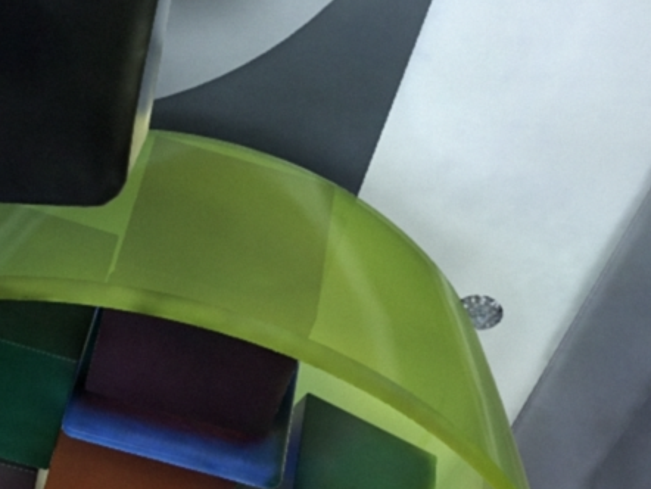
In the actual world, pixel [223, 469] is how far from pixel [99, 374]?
They're about 2.0 cm apart.

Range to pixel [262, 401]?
Its depth is about 16.9 cm.

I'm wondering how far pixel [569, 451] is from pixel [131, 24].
Somewhere around 13.6 cm.

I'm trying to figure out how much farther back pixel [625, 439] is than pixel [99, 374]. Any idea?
Roughly 7.2 cm.

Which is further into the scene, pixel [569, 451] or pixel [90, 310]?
Pixel [569, 451] is deeper.

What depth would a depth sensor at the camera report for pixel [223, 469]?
Estimated at 17.0 cm.

